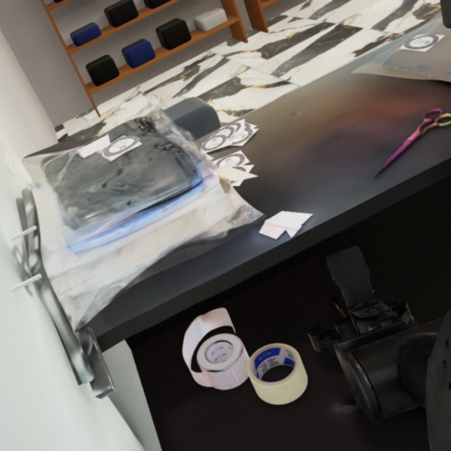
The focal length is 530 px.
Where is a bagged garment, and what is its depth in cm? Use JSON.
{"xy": [154, 172], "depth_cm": 69.1}
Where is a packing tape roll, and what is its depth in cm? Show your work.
Position in the image: (281, 394)
Opposite edges: (266, 345), (289, 402)
Apparent size = sqrt((289 - 266)^2 + (402 - 345)^2) = 61 px
Real size ≈ 10.2 cm
Depth = focal length * real size / apparent size = 530 * 10.2 / 61 = 88.6 cm
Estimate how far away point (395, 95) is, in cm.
84.9
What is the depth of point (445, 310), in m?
1.308
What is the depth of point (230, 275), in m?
0.669
